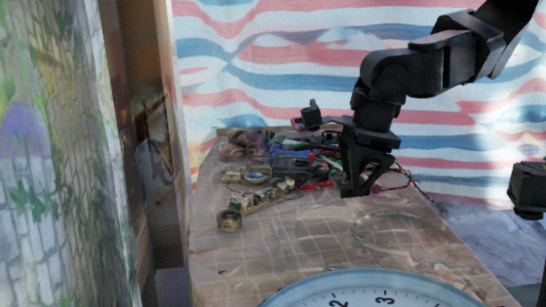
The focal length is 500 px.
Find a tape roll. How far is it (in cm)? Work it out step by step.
Position in the image: (228, 222)
Opposite edges: (216, 220), (241, 220)
Size in the image = 241 - 216 = 25 px
Physical size ~ 4.2 cm
Distance = focal length * physical size / size in the image = 500 * 4.2 / 25 = 84.0 cm
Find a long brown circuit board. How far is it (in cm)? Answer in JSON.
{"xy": [246, 208], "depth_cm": 90.4}
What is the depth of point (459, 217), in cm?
191.8
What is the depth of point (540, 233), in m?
1.793
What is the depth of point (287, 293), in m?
0.572
